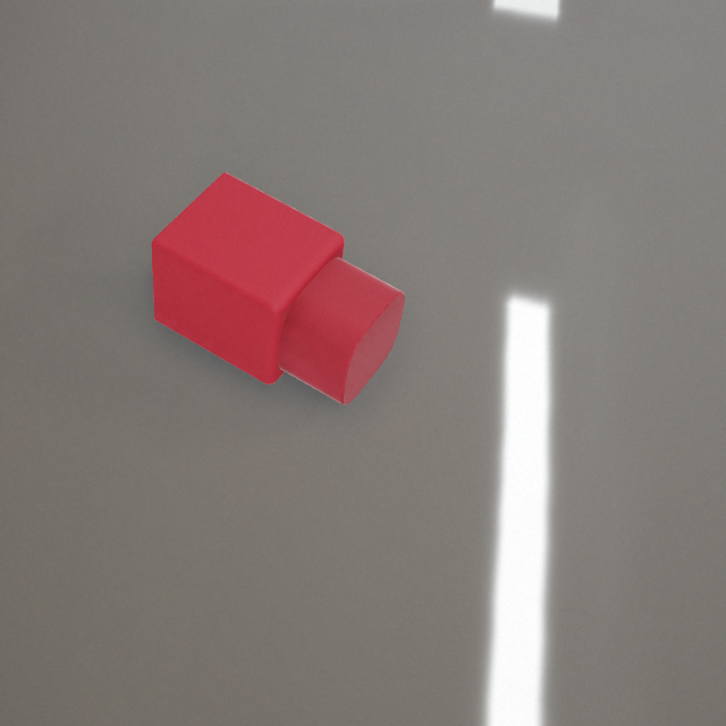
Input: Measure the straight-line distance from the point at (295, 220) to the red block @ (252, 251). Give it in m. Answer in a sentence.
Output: Going straight from the point at (295, 220) to the red block @ (252, 251) covers 0.015 m.
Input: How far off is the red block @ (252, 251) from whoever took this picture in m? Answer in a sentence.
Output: The depth of the red block @ (252, 251) is 0.310 m.
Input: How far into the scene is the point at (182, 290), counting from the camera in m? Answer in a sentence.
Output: The point at (182, 290) has a depth from the camera of 0.316 m.
